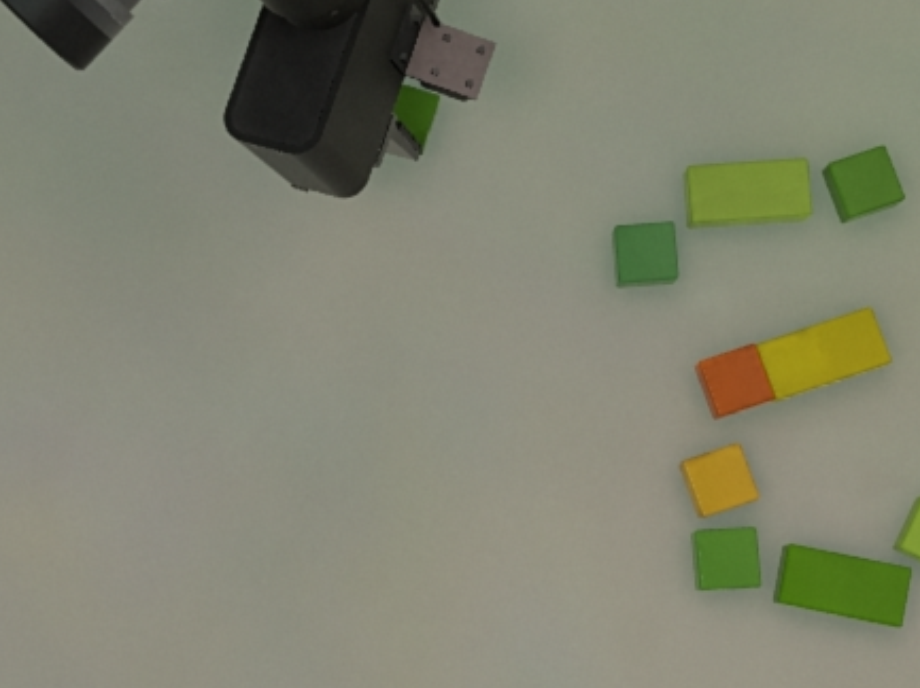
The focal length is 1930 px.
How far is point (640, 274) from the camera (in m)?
0.94
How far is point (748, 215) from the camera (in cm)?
94.0
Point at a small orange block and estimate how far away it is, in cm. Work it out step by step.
Position in the image: (736, 379)
Edge pixels: (703, 392), (764, 371)
Size in the image = √((764 - 703)² + (392 - 371)²) = 65 px
True size ≈ 3.0 cm
Distance from the camera = focal length × true size / size in the image = 1930 × 3.0 / 65 = 89.1 cm
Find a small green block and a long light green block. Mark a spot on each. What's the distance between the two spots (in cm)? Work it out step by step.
Small green block: at (734, 548), depth ≈ 92.3 cm
Long light green block: at (736, 183), depth ≈ 94.3 cm
Gap across the image ≈ 17.7 cm
Depth gap = 94.3 - 92.3 = 2.0 cm
Straight-line distance = √(gap across the image² + depth gap²) = √(17.7² + 2.0²) = 17.8 cm
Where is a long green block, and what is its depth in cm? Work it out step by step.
Position in the image: (884, 585)
Edge pixels: (777, 572), (906, 598)
Size in the image = √((906 - 777)² + (598 - 572)²) = 132 px
True size ≈ 6.0 cm
Distance from the camera = focal length × true size / size in the image = 1930 × 6.0 / 132 = 87.7 cm
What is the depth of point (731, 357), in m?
0.93
